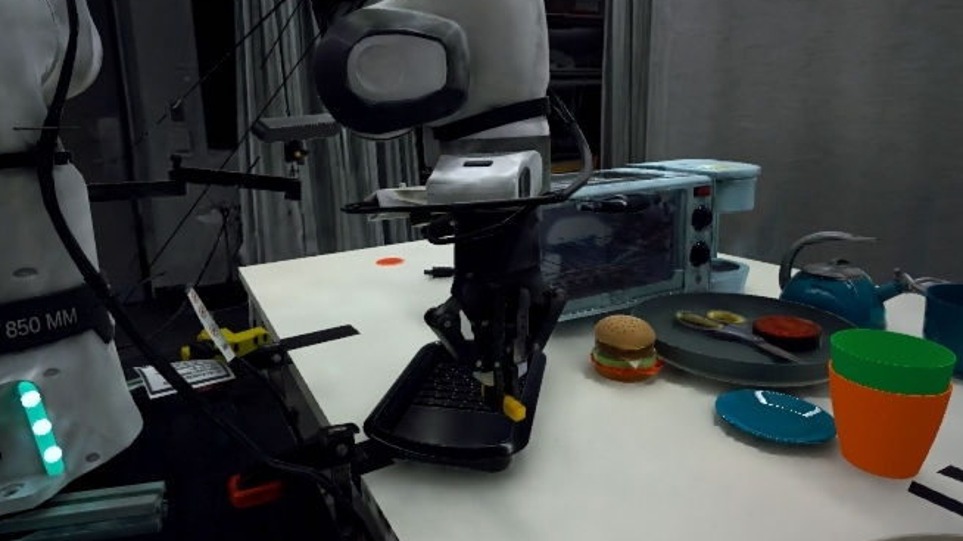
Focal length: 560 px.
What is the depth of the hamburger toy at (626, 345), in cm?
62.6
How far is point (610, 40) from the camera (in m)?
1.781
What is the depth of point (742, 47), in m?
1.371
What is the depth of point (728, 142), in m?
1.438
